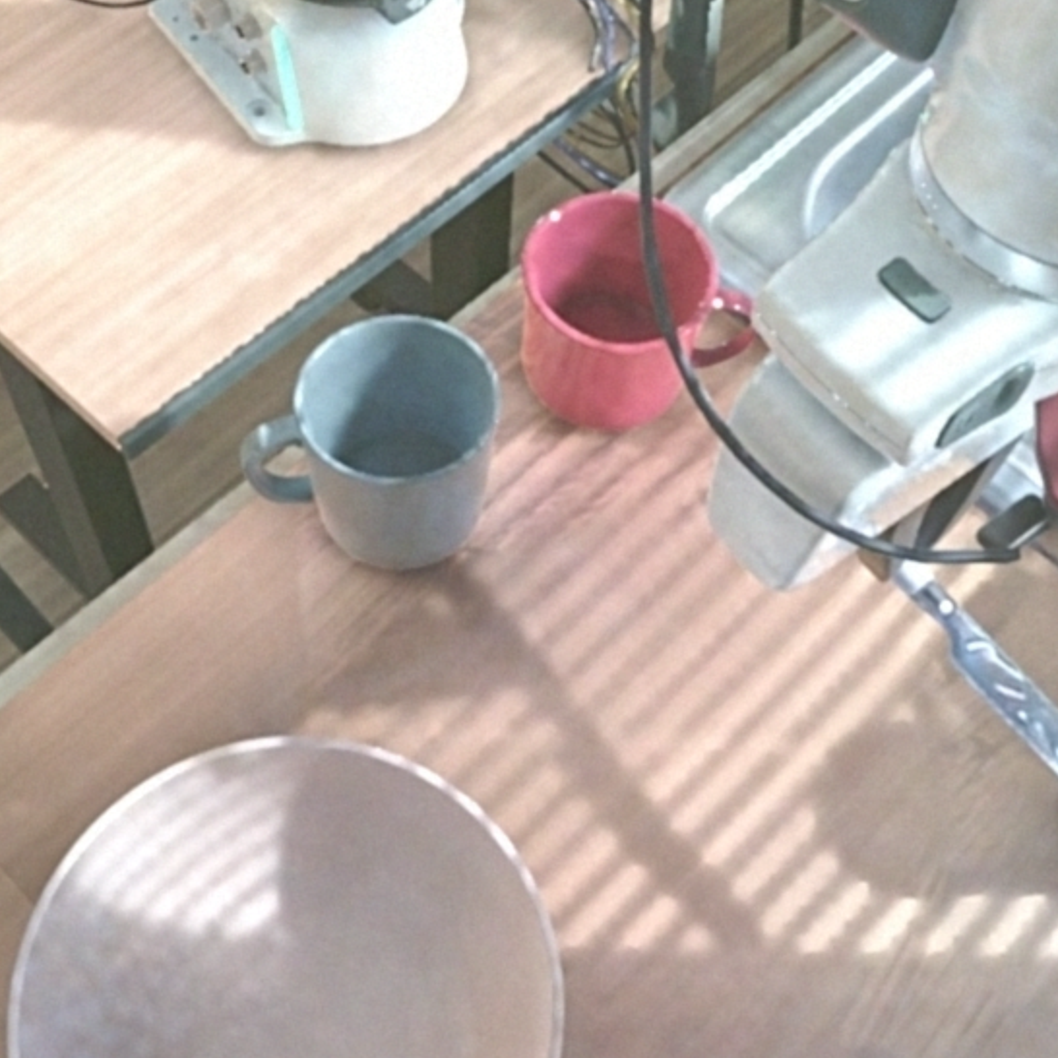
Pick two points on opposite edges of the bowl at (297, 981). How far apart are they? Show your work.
Actual span ≈ 19.3 cm
Opposite edges: (9, 988), (563, 988)
Apparent span = 563 - 9 = 554 px
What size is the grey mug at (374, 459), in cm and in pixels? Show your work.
Actual span ≈ 10.7 cm
Opposite edges: (329, 530), (458, 331)
Apparent span = sqrt((458 - 329)^2 + (530 - 331)^2) = 237 px
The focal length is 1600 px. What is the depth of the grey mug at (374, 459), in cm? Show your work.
Distance = focal length * actual span / apparent span = 1600 * 10.7 / 237 = 72.2 cm
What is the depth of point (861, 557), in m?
0.609
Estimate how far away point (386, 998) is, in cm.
63.1
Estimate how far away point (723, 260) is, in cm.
81.8
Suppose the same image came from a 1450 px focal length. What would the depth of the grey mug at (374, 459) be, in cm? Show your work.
Distance = focal length * actual span / apparent span = 1450 * 10.7 / 237 = 65.5 cm
